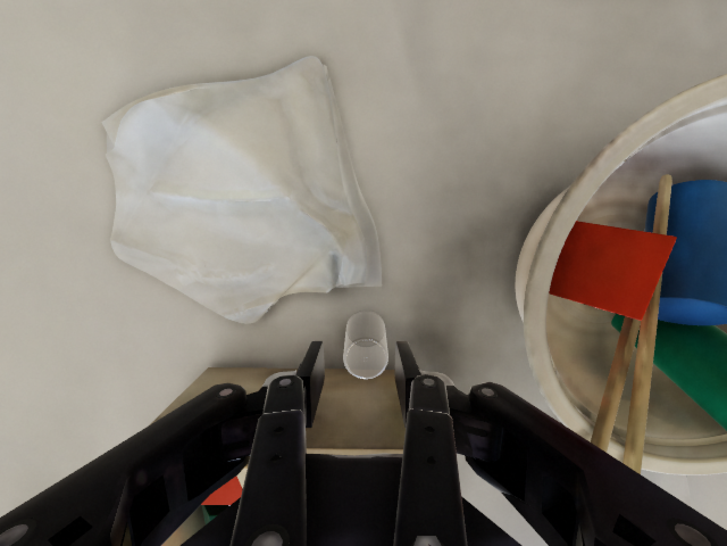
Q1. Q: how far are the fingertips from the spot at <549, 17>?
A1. 19.0 cm

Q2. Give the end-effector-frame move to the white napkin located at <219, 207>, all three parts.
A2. 7.3 cm to the left, 7.6 cm up and 1.5 cm forward

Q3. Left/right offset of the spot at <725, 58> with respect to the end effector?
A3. 18.1 cm to the right

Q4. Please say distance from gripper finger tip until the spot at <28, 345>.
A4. 20.2 cm

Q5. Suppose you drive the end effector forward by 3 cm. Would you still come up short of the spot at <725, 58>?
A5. no

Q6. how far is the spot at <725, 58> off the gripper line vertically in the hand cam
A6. 14.8 cm up

